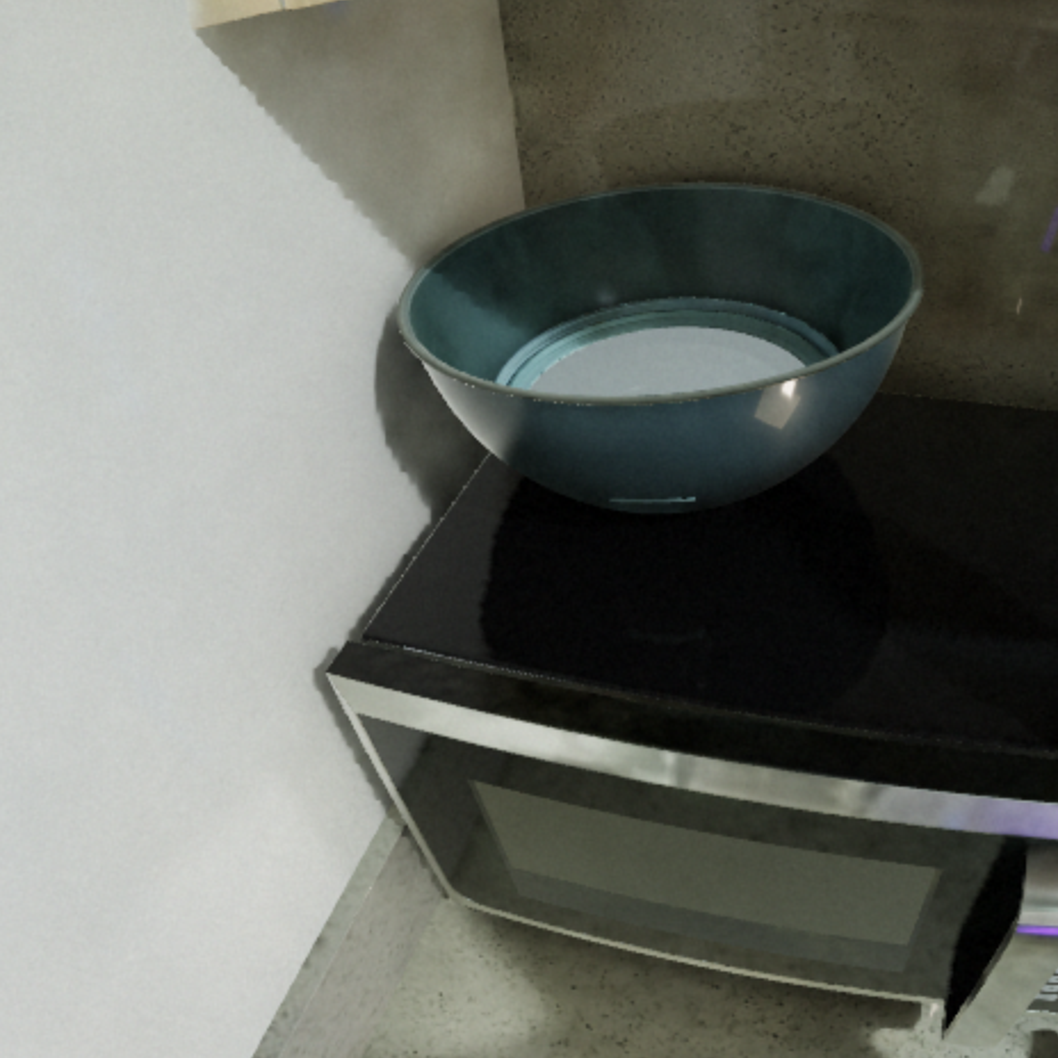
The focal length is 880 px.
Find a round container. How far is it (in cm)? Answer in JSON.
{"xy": [687, 235], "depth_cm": 62.0}
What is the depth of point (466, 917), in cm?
58.4
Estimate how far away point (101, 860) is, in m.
0.309
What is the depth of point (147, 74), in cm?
30.0
